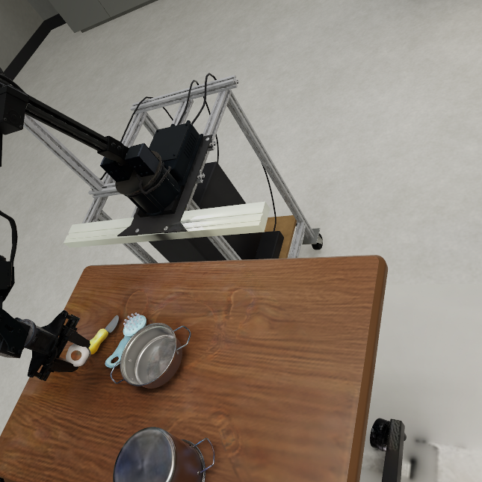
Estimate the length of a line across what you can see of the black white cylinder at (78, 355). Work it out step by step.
Actual size ≈ 3.2 cm
Edge pixels: (68, 350), (87, 360)
Size in the image = √((87 − 68)² + (360 − 350)²) = 21 px
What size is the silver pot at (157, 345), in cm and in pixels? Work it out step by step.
Actual size ≈ 9.9 cm
Edge pixels: (136, 385), (169, 326)
Size in the image = √((169 − 136)² + (385 − 326)²) = 68 px
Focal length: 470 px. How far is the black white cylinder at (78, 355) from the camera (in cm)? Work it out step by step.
Depth = focal length × actual size ÷ size in the image = 470 × 3.2 ÷ 21 = 71.6 cm
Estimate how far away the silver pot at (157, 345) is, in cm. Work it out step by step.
Depth = focal length × actual size ÷ size in the image = 470 × 9.9 ÷ 68 = 68.4 cm
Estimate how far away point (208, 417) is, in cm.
63.2
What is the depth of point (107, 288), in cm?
89.1
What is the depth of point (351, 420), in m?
0.540
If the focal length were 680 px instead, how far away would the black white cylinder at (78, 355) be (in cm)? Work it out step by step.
Depth = focal length × actual size ÷ size in the image = 680 × 3.2 ÷ 21 = 103.6 cm
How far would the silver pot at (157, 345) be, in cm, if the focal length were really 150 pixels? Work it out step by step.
Depth = focal length × actual size ÷ size in the image = 150 × 9.9 ÷ 68 = 21.8 cm
